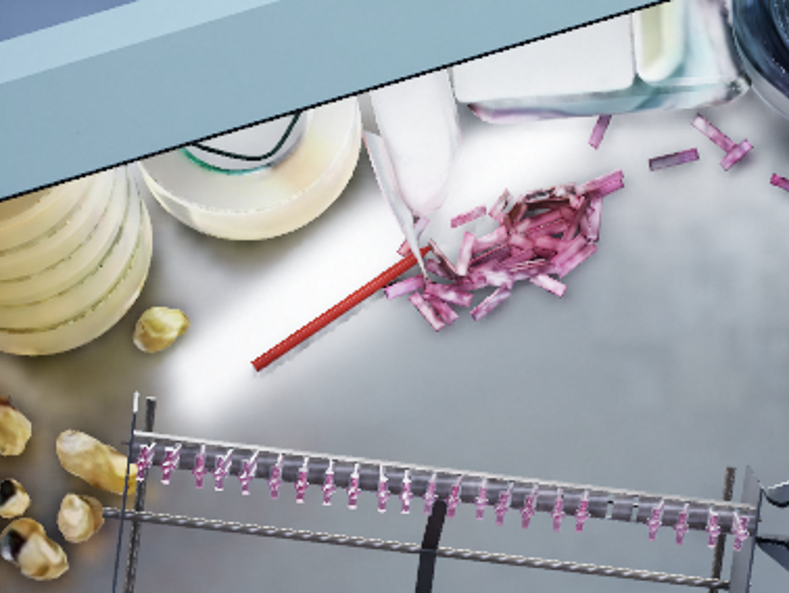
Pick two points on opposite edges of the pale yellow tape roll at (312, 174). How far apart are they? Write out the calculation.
True size ≈ 11.0 cm
Edge pixels: (166, 210), (358, 153)
Size in the image = sqrt((358 - 166)^2 + (210 - 153)^2) = 200 px
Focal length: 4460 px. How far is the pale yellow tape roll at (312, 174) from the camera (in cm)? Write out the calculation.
Depth = focal length * true size / size in the image = 4460 * 11.0 / 200 = 245.3 cm
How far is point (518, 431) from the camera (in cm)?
243.2
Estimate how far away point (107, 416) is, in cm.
244.0
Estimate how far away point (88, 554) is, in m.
2.42
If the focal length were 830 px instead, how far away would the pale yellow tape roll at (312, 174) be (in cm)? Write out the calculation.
Depth = focal length * true size / size in the image = 830 * 11.0 / 200 = 45.6 cm
